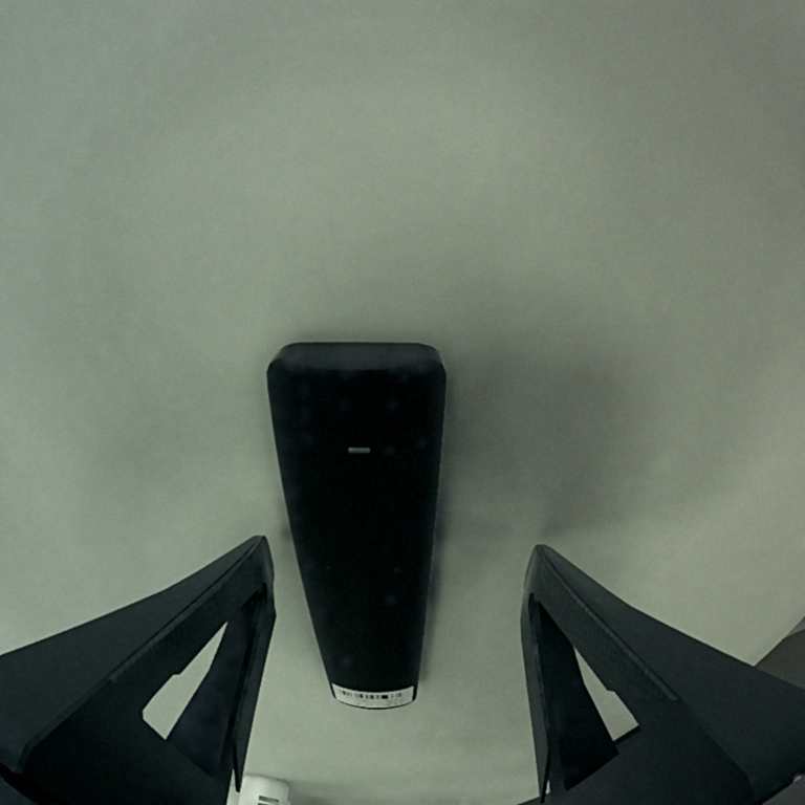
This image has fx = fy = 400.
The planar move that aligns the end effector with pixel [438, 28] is 8mm to the right and 118mm up.
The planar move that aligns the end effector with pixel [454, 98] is 11mm to the right and 102mm up.
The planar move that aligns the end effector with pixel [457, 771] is 47mm to the right and 303mm down.
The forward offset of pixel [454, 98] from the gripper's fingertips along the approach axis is 8mm.
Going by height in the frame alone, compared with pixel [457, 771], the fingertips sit higher.
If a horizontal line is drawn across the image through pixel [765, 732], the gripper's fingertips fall above it.
